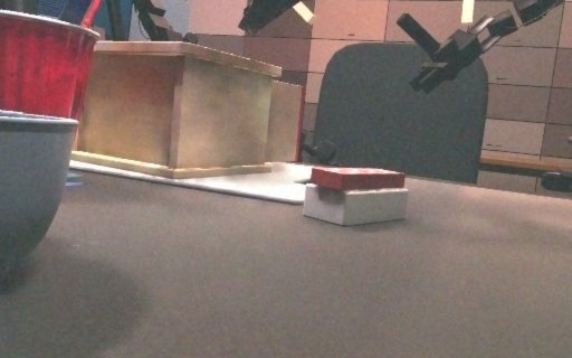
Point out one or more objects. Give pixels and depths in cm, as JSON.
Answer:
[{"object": "wooden drawer box", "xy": [149, 94], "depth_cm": 44.0}, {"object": "white cutting board", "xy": [265, 189], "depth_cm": 41.4}, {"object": "toy salmon slice", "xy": [373, 181], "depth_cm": 33.5}]

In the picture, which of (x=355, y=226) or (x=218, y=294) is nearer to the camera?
(x=218, y=294)

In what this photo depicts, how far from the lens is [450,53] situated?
0.84 meters

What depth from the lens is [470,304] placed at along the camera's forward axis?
19.2 centimetres

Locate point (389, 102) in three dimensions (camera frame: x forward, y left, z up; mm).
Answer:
(1333, -269, 199)

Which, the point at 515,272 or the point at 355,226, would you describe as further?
the point at 355,226

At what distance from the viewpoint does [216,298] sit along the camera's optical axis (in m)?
0.17

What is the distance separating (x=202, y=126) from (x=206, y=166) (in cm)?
3.5

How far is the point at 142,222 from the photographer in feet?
0.90

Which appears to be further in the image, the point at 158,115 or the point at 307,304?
the point at 158,115

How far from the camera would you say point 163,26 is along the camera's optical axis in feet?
3.31

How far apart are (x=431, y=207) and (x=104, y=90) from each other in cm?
31.1

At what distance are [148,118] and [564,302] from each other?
1.133ft

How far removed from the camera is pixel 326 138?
1388 millimetres

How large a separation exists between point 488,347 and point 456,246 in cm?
14.3

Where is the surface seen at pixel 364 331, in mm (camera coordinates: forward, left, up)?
(157, -24, -47)

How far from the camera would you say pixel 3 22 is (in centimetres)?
31.4

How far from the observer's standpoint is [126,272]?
190mm
